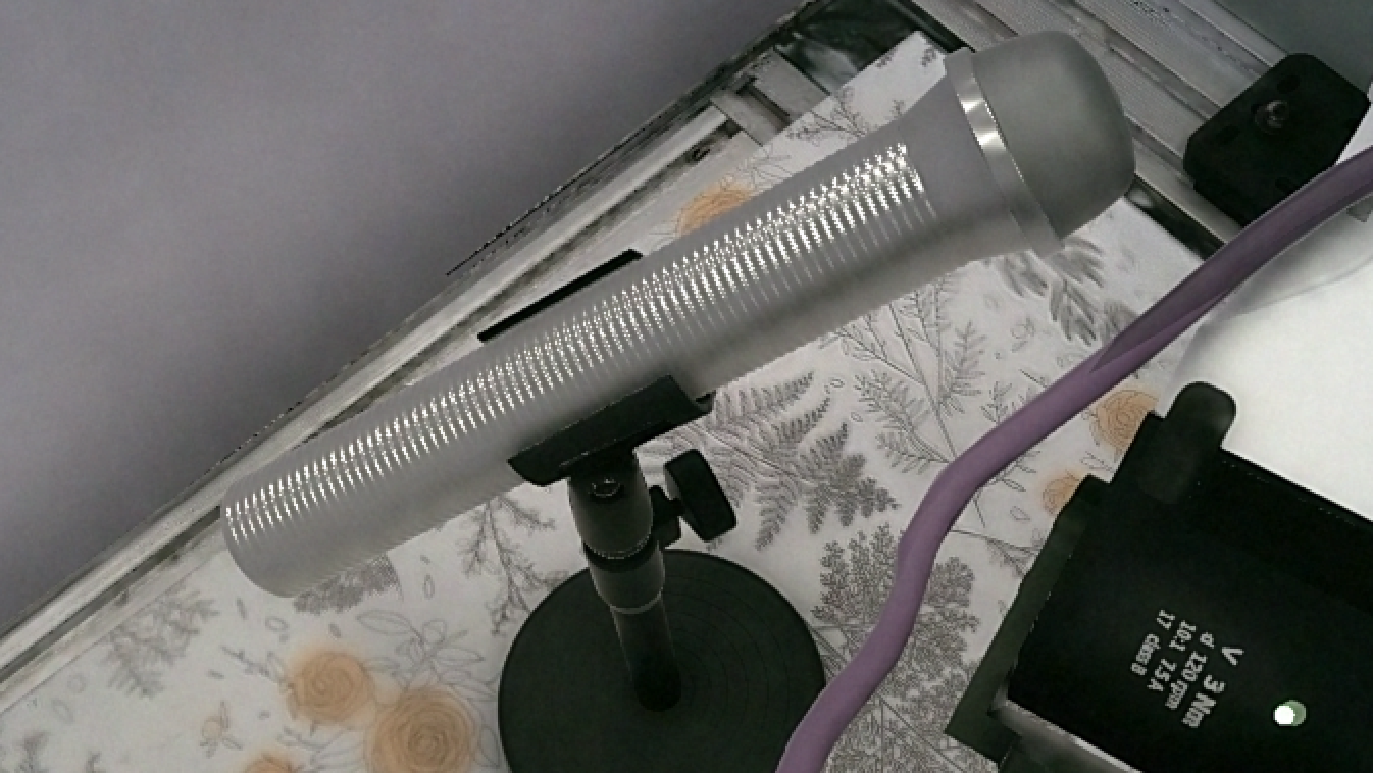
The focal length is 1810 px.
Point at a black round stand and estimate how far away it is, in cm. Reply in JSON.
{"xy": [672, 757], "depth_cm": 60.8}
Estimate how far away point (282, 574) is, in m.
0.449
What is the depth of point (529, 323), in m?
0.429
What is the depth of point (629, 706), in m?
0.615
